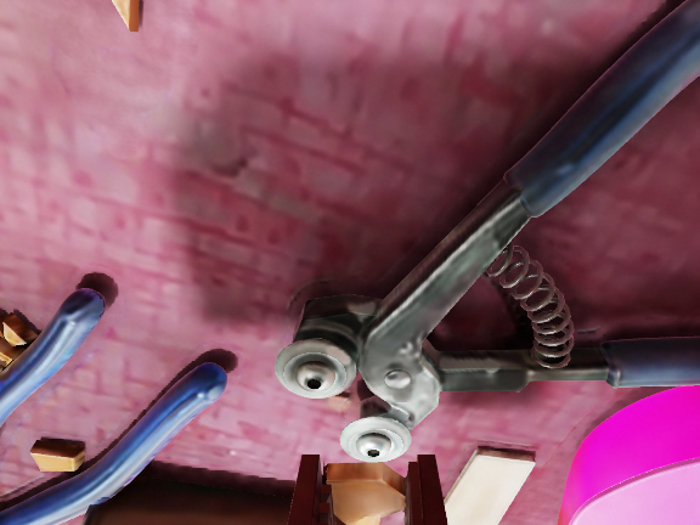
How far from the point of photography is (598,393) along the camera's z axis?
155 mm

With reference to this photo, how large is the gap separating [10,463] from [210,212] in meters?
0.143

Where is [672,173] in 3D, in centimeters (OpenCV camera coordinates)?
(7.8, -2.2, 11.1)

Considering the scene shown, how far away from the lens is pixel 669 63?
85mm

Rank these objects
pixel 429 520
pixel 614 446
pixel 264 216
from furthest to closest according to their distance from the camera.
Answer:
pixel 614 446, pixel 264 216, pixel 429 520

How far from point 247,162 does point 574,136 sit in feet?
0.238

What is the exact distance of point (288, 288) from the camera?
0.135 m

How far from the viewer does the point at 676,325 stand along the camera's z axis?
5.42 inches

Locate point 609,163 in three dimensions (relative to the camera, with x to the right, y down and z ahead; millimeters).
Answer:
(62, -24, 111)

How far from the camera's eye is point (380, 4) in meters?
0.094

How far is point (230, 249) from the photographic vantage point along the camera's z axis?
128 mm

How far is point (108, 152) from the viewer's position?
4.50 inches

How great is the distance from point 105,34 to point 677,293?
0.514 ft

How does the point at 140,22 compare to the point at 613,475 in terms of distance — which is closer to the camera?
the point at 140,22

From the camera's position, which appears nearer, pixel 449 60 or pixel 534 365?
pixel 449 60

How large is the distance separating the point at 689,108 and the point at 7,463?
0.808 ft

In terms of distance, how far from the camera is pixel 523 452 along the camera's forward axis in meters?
0.175
